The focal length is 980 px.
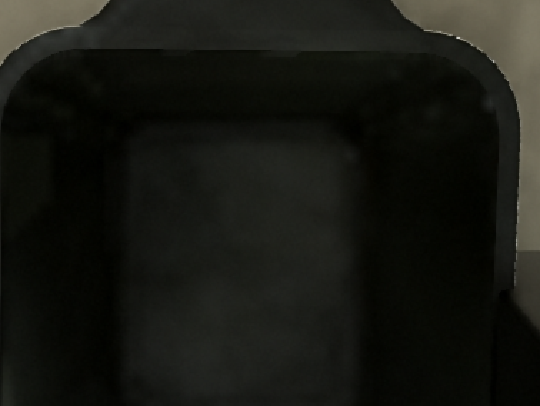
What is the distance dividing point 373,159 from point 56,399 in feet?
0.124

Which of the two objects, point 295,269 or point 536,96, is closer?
point 295,269

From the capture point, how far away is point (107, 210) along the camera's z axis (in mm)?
96

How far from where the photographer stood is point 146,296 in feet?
0.326

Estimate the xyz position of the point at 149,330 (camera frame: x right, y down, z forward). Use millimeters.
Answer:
(-12, 13, 100)

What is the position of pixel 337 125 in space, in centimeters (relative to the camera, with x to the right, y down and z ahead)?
(0.7, -0.8, 9.8)

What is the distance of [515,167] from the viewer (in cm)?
8.0

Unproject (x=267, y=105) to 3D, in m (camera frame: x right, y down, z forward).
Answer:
(0.000, -0.009, 0.094)

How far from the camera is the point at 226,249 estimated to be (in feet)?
0.325

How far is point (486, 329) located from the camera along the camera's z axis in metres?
0.082

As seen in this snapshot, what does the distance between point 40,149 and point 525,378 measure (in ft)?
0.141

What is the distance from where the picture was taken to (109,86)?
87 mm

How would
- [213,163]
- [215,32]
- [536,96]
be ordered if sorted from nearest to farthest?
[215,32] → [213,163] → [536,96]

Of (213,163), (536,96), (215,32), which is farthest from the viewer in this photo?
(536,96)

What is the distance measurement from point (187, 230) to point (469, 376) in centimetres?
3.1

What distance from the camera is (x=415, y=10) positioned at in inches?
5.18

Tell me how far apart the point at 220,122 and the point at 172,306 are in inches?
0.76

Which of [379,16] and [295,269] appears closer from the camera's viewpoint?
[379,16]

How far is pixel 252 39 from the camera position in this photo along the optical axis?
77 mm

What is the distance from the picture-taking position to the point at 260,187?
9.9cm
